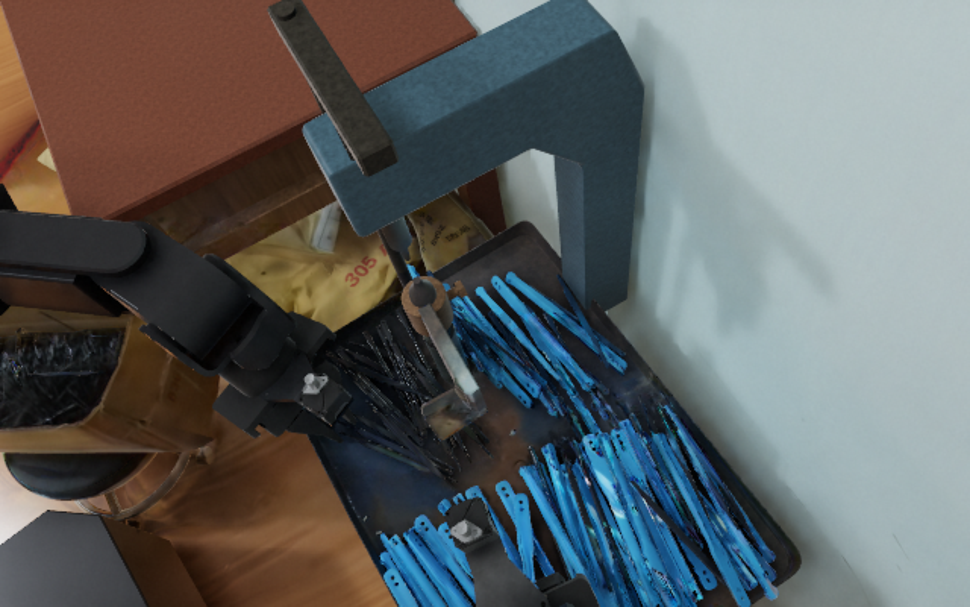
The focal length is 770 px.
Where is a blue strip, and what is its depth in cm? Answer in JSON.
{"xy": [655, 481], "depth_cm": 62.3}
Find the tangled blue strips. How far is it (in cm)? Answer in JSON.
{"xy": [576, 557], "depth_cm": 58.9}
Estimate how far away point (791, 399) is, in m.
0.54
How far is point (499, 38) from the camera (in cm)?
43.5
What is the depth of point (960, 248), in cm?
32.0
